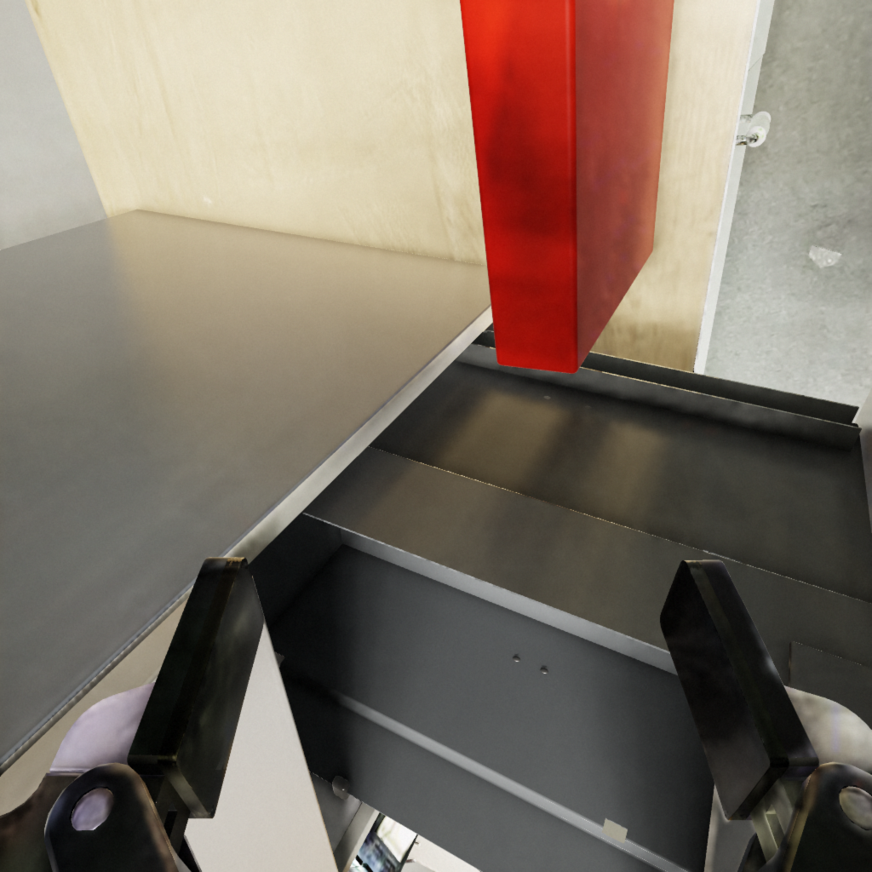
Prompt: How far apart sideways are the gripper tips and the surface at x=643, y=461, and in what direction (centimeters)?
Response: For the surface at x=643, y=461: 11.4 cm right.

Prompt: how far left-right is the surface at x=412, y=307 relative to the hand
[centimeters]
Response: About 2.2 cm left, I think.

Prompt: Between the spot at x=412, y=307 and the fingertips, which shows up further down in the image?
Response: The fingertips are further down in the image.

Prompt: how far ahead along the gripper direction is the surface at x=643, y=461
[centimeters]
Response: Looks like 16.8 cm.

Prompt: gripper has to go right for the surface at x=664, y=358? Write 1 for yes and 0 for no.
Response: 1

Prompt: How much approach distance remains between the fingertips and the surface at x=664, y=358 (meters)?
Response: Estimated 0.312 m.

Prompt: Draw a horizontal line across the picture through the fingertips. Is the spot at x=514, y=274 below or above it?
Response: In the picture, the spot at x=514, y=274 is above the fingertips.

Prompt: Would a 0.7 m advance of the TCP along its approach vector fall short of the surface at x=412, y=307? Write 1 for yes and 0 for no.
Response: 0

